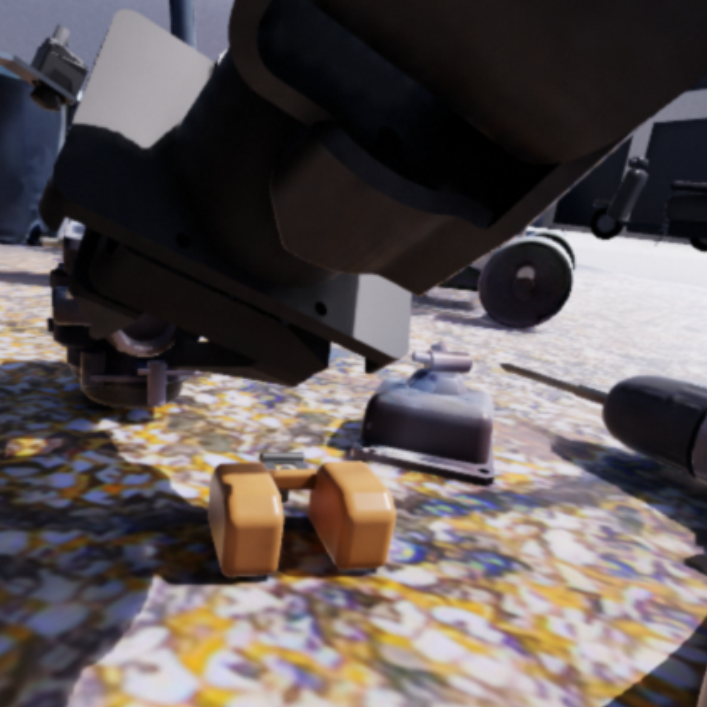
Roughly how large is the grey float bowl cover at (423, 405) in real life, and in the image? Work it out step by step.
Physical size ≈ 5.0 cm
Opposite edges: (373, 394), (492, 421)
Size in pixels = √((492 − 373)² + (421 − 394)²) = 122 px
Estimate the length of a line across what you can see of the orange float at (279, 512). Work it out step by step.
Physical size ≈ 5.4 cm
Opposite edges: (207, 517), (393, 505)
Size in pixels = √((393 − 207)² + (517 − 505)²) = 186 px
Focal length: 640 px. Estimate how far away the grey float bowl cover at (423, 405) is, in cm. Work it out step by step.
Depth = focal length × physical size ÷ size in pixels = 640 × 5.0 ÷ 122 = 26.2 cm
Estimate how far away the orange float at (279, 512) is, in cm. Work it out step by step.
Depth = focal length × physical size ÷ size in pixels = 640 × 5.4 ÷ 186 = 18.6 cm
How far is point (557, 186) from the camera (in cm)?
12.6
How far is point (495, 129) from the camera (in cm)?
12.0
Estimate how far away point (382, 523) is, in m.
0.18
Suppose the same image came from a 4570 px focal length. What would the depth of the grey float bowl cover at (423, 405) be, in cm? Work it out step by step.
Depth = focal length × physical size ÷ size in pixels = 4570 × 5.0 ÷ 122 = 187.3 cm
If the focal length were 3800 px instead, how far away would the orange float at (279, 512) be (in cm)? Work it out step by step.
Depth = focal length × physical size ÷ size in pixels = 3800 × 5.4 ÷ 186 = 110.3 cm
